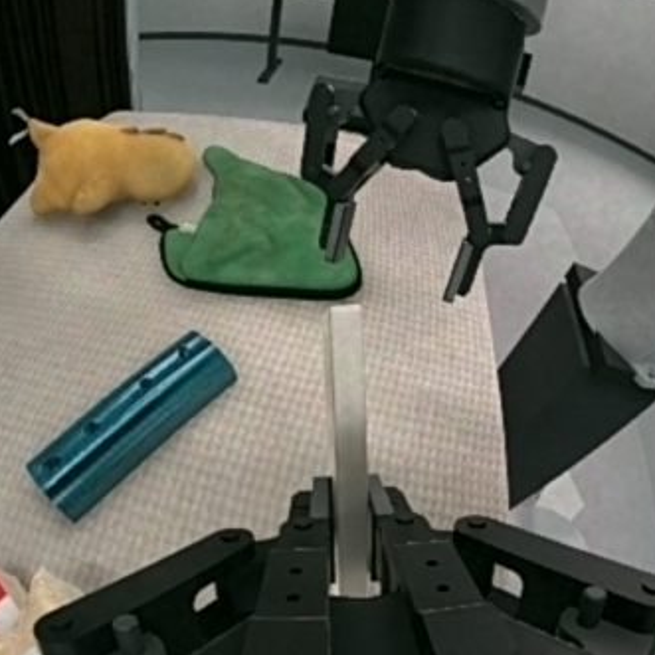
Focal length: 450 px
As the crow flies, the spot at 466,268 to the teal long block at 117,438 is 25.0 centimetres.
From the camera's viewpoint, the farther of the teal long block at 117,438 and the spot at 242,234 is the spot at 242,234.
The yellow plush toy at 86,153 and the green cloth at 234,252 sit about 21.1 centimetres from each other.
The range from the camera to the green cloth at 234,252 is 43.3 centimetres.
